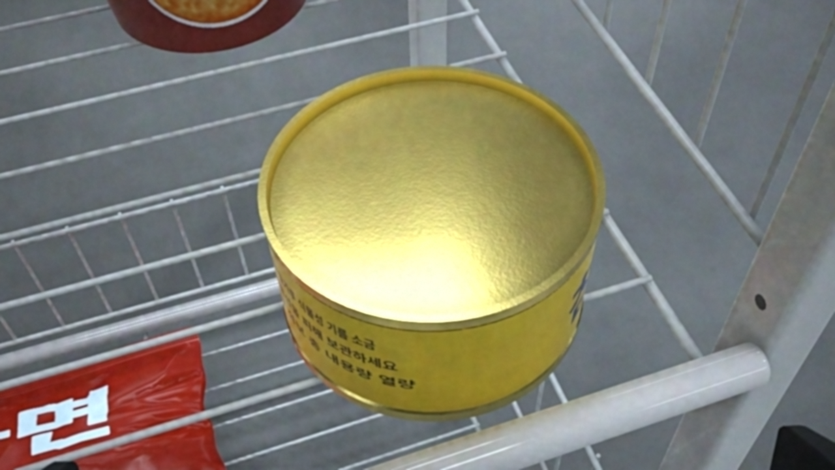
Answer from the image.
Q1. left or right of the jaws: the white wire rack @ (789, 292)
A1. right

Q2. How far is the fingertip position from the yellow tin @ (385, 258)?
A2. approximately 7.0 centimetres

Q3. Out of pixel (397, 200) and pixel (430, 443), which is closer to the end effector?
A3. pixel (397, 200)

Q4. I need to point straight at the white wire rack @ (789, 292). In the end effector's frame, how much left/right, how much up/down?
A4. 7.7 centimetres to the right, 1.4 centimetres down

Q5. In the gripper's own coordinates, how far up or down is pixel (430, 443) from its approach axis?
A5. 29.1 centimetres down

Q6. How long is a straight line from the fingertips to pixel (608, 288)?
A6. approximately 11.6 centimetres

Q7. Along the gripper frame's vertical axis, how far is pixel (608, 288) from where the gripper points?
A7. 3.3 centimetres down

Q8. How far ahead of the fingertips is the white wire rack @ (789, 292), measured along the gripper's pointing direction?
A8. approximately 6.7 centimetres

